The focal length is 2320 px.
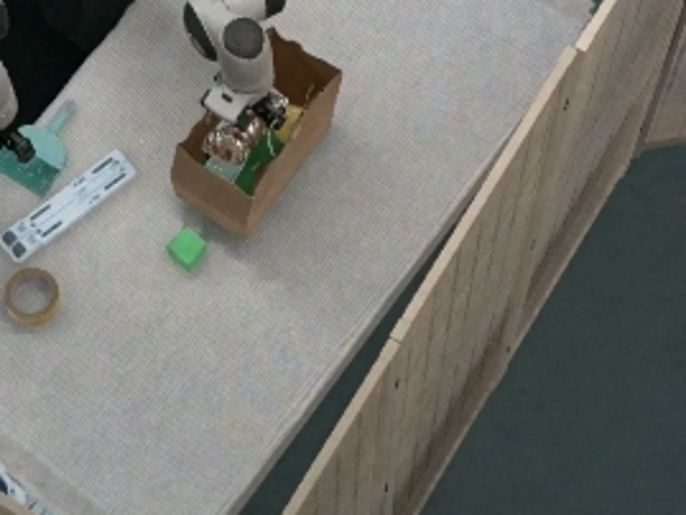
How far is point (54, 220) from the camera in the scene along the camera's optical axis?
4280 millimetres

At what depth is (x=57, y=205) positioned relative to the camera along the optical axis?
4290 mm

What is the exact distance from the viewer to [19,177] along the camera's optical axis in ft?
14.16

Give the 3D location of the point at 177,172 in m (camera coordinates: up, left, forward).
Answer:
(0.153, 0.297, 4.146)

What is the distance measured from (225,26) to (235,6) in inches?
2.56

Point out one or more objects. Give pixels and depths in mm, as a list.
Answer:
- paper bag [228, 207]: 4132 mm
- teal hand brush [54, 159]: 4327 mm
- white folding laptop stand [93, 189]: 4301 mm

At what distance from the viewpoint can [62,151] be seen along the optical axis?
14.212 feet

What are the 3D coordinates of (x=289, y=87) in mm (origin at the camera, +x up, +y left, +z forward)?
(316, 99, 4311)

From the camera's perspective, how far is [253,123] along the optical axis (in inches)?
159.28

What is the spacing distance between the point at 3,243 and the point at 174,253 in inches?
12.70

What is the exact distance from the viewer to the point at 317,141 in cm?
432.3

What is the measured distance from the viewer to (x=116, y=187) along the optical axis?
169.43 inches

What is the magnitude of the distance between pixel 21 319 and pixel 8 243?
155mm

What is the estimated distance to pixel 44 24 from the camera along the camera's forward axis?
5.05 m
